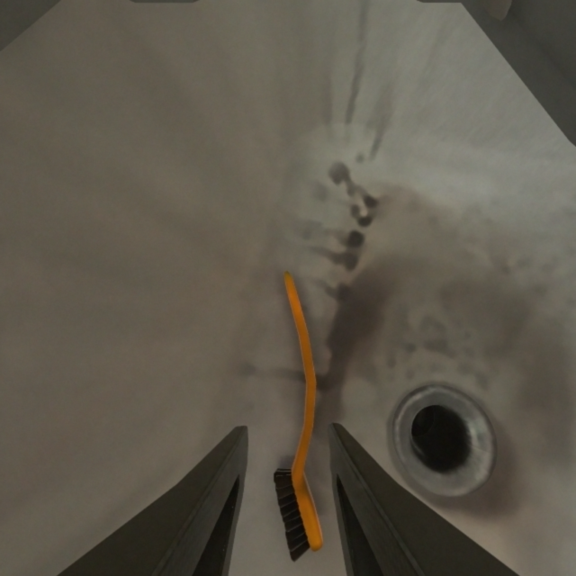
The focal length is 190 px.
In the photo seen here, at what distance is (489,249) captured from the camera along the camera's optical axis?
5.14 inches

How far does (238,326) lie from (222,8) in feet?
0.433

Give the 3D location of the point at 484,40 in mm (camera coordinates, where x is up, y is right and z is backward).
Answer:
(114, 91, -87)

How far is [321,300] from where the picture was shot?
0.132 m

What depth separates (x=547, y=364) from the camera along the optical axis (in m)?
0.115

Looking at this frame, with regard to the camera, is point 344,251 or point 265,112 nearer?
point 265,112

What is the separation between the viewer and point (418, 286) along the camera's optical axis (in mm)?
134

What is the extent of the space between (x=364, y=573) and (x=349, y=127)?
20.5 cm

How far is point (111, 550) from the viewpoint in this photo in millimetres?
29

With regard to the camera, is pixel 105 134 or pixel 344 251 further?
pixel 344 251

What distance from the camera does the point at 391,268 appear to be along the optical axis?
0.136 metres

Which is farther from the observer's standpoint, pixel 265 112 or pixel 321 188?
pixel 321 188

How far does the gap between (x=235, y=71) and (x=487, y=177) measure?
16.7cm

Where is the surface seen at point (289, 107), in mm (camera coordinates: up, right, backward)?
(109, 1, -114)

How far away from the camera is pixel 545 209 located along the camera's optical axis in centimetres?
12.7

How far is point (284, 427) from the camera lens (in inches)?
4.67

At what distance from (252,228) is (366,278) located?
0.087 meters
